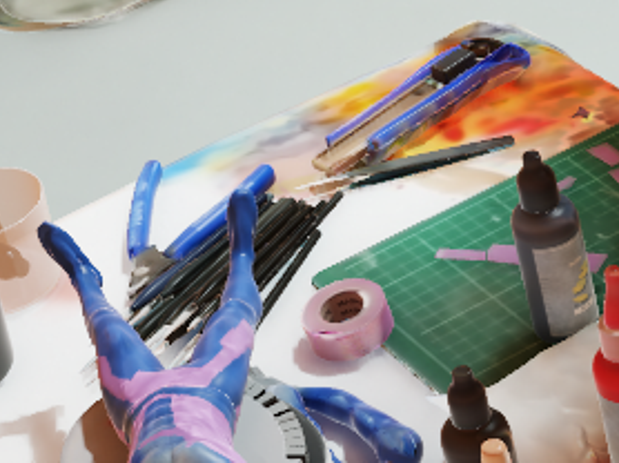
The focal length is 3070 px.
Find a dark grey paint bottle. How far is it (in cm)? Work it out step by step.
Location: (557, 306)
Endpoints: (521, 277), (587, 263)
Size in the image = √((587 - 521)² + (277 - 263)²) = 67 px
Physical size ≈ 3.4 cm
Distance = focal length · physical size / size in the image = 3070 · 3.4 / 67 = 155.8 cm
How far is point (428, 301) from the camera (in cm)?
159.9
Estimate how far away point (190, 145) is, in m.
3.141
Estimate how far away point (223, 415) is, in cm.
140.2
